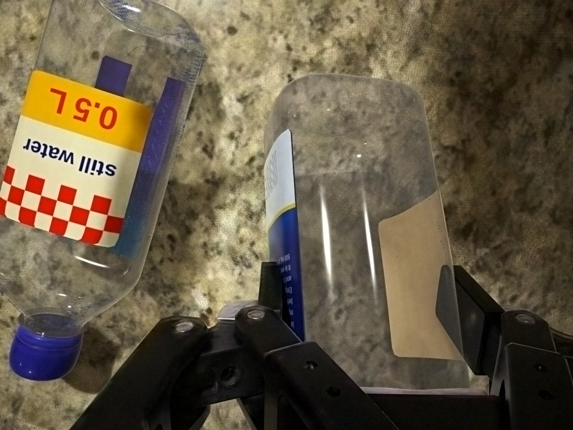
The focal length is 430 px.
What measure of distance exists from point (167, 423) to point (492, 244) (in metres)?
0.213

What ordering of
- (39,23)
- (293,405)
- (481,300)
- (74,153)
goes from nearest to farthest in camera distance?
(293,405)
(481,300)
(74,153)
(39,23)

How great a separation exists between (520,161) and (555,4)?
0.284ft

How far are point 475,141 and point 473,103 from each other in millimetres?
21

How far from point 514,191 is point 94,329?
0.251 metres

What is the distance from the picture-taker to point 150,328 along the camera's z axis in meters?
0.247

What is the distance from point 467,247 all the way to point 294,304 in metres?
0.149

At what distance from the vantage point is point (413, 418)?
0.085 meters

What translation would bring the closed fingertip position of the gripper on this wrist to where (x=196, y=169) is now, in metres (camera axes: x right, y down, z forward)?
(-0.078, -0.051, 0.072)

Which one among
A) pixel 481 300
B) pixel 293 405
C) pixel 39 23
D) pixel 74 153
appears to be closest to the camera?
pixel 293 405

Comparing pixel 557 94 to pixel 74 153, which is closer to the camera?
pixel 74 153

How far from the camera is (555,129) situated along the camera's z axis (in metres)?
0.243

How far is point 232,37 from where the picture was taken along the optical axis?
235mm

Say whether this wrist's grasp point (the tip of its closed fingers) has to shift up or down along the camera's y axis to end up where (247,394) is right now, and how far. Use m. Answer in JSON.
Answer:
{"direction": "down", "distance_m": 0.023}

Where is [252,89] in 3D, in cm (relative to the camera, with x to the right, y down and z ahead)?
(-1.9, -6.9, 23.7)

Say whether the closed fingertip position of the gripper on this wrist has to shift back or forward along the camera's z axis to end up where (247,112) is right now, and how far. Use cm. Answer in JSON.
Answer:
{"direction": "forward", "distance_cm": 7.0}

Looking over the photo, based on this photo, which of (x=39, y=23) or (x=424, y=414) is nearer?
(x=424, y=414)

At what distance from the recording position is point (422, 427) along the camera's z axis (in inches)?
3.26

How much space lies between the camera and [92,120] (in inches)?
6.92

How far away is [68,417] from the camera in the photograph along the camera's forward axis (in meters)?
0.251

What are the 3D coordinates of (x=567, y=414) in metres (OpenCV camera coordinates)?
(0.051, 0.036, 0.078)

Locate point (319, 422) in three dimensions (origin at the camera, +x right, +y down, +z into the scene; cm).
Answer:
(0.6, 3.6, 7.6)

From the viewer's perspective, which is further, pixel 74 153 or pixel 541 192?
pixel 541 192

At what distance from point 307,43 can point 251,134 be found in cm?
5.8

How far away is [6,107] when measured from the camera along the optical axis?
23.5 cm

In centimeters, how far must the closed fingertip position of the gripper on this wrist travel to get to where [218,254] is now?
10.1

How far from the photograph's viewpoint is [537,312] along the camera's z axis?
0.252 meters
